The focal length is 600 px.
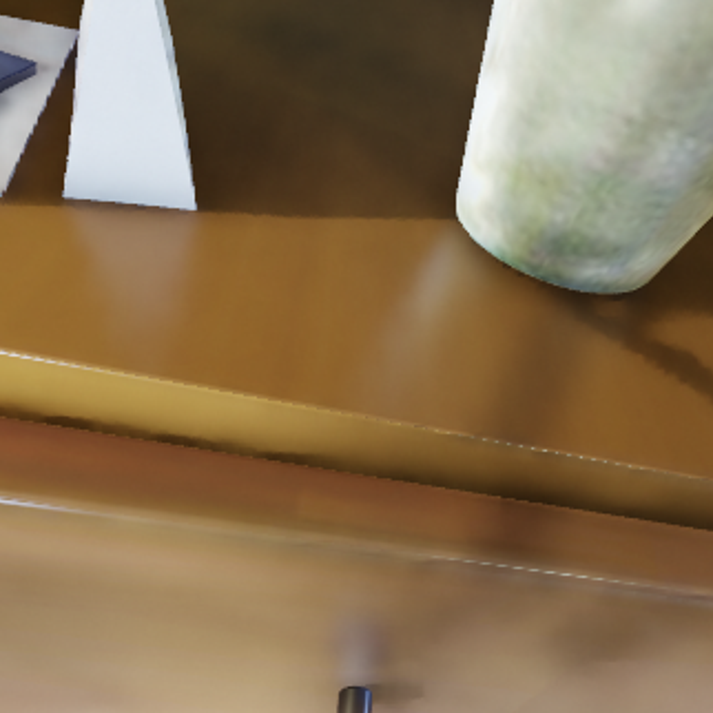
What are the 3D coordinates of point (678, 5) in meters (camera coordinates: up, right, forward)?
(0.053, 0.050, 0.096)

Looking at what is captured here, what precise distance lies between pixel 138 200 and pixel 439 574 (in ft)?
0.302

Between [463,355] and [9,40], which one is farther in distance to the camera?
[9,40]

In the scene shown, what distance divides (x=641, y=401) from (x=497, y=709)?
0.084 metres

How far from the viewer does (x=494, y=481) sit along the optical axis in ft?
0.342

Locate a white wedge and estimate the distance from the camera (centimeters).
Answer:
(131, 34), 11.0 centimeters

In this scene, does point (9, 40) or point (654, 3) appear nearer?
point (654, 3)

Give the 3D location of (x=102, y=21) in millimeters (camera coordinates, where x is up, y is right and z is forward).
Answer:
(53, -40, 108)

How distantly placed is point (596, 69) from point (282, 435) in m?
0.083

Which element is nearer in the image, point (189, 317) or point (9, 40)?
point (189, 317)

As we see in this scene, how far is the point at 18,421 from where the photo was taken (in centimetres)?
9.6

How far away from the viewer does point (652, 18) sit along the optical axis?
9.8cm

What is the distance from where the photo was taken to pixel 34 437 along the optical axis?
9.4 centimetres

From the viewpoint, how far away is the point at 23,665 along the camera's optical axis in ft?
0.411

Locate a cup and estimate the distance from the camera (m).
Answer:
(647,7), 0.098 m

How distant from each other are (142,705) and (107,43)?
0.459 feet

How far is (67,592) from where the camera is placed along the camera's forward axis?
0.103 m

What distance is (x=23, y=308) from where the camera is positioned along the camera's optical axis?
0.321ft

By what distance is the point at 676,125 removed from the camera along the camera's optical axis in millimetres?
107
